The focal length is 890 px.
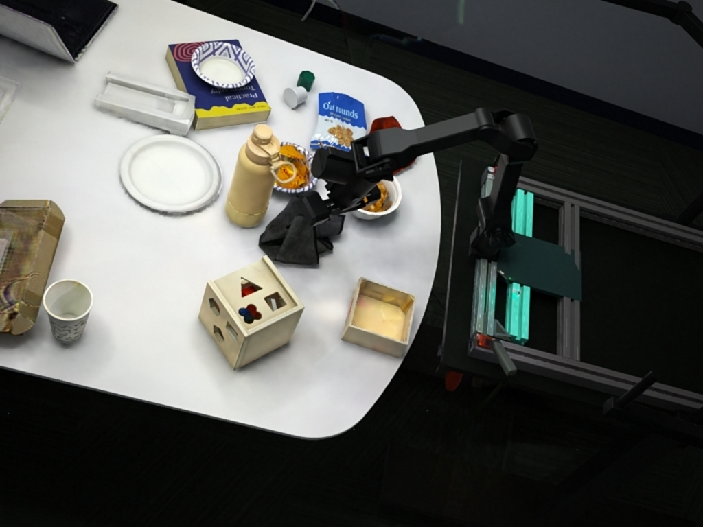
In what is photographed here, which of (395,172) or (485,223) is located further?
(395,172)

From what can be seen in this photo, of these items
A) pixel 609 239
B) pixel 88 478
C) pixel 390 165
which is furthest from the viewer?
pixel 88 478

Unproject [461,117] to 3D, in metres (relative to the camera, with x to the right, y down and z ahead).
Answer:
(0.197, -0.263, 1.606)

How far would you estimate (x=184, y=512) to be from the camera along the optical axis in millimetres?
2359

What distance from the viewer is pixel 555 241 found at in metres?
2.081

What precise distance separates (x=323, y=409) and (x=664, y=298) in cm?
85.6

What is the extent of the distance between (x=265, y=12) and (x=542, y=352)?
2186 mm

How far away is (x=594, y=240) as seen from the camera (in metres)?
2.115

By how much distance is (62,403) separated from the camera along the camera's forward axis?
7.990ft

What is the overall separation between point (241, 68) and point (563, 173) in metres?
1.700

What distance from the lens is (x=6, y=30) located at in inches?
81.08

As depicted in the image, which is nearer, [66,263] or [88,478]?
[66,263]

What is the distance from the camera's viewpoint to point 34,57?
6.882 ft

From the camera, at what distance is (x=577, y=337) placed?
1.889m

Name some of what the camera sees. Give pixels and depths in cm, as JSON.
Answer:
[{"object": "beige water bottle", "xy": [254, 174], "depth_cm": 183.6}, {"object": "patterned bowl", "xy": [222, 64], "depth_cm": 218.4}, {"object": "white plastic tray", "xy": [139, 108], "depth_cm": 204.1}, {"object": "patterned paper cup", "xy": [74, 306], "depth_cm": 172.5}, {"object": "wooden shape sorter", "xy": [280, 322], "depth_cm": 172.4}, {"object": "light brown box", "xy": [387, 315], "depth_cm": 195.1}]

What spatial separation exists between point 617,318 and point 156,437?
1272 mm

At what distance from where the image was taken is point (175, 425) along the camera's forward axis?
2.485 metres

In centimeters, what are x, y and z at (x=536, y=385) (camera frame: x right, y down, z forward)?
(38.1, 25.2, 183.5)
